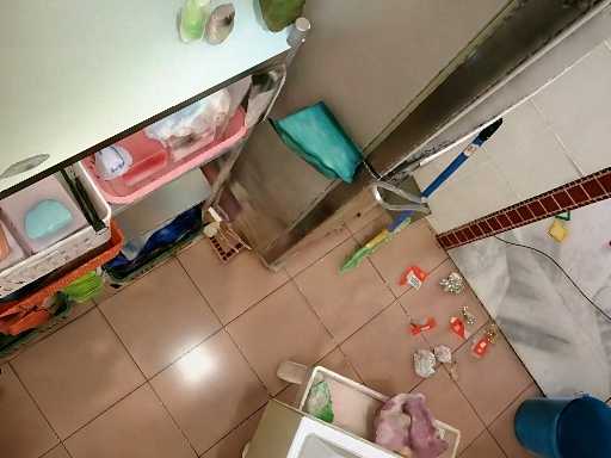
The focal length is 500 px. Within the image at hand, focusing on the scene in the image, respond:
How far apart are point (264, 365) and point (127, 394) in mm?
456

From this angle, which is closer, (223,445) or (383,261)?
(223,445)

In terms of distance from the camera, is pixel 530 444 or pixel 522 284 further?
pixel 522 284

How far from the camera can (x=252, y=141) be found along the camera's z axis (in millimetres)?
1149

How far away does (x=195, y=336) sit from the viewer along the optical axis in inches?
67.33

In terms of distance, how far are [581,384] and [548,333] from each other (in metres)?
0.25

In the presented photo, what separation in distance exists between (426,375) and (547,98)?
3.512 feet

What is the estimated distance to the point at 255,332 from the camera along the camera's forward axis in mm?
1767

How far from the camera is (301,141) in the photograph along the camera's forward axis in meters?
0.84

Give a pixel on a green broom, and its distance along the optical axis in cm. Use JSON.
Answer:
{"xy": [480, 140], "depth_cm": 112.2}

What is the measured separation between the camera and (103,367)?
1.62 meters

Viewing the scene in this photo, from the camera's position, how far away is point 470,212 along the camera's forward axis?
1.77m

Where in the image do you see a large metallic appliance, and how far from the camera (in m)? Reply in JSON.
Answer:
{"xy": [494, 79], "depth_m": 0.481}

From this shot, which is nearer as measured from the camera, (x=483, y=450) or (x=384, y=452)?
(x=384, y=452)

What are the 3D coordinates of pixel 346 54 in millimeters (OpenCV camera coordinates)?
(54, -229, 655)

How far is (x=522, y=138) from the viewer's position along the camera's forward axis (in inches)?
55.20

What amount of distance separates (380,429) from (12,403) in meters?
1.11

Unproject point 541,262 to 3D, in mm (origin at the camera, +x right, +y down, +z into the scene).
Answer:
(1004, 145, 2132)

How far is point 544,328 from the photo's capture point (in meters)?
2.07
